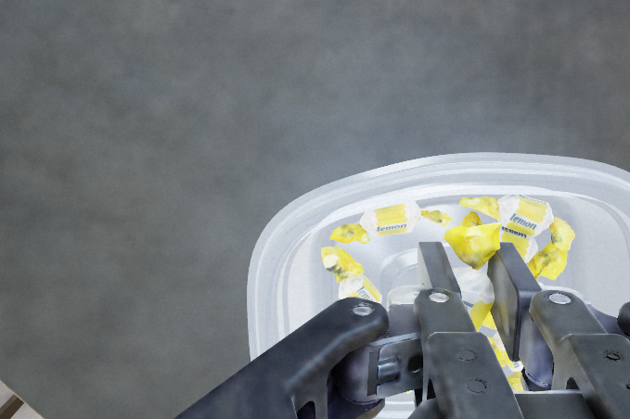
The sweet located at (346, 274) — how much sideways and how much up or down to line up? Left: 41 millimeters and down: 36 millimeters
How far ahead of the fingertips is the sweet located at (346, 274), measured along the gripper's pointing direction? 71 millimeters
